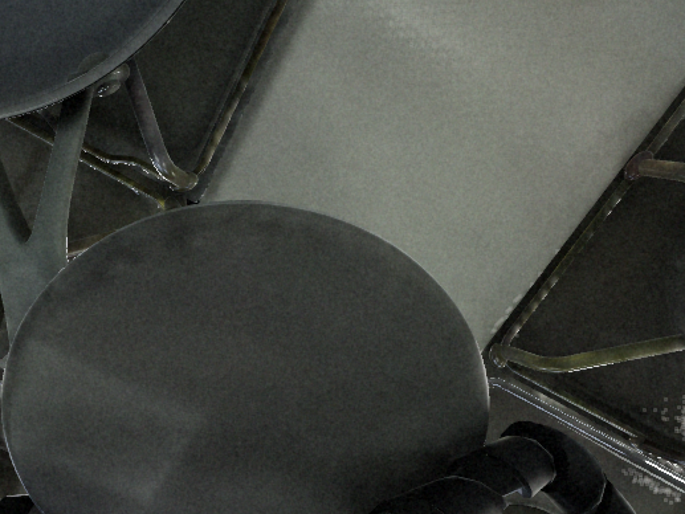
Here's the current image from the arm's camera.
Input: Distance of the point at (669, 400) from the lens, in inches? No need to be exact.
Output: 12
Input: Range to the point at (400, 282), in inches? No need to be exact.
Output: 3
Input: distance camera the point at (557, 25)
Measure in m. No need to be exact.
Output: 0.23
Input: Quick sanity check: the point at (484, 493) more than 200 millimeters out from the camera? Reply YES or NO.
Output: NO.
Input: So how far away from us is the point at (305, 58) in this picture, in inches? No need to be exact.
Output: 8
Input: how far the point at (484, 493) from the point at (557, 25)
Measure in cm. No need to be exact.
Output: 22
